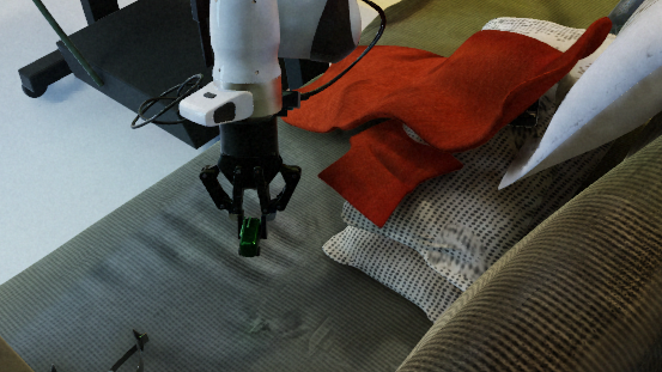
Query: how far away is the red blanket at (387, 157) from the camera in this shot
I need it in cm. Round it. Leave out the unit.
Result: 114
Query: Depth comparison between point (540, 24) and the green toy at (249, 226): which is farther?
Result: point (540, 24)
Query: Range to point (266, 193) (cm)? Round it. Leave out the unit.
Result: 111
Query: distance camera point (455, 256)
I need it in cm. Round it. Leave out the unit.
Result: 107
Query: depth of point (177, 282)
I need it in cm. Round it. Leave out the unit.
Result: 119
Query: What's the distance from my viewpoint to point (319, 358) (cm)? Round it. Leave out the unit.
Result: 108
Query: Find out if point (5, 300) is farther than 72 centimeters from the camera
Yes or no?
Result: yes
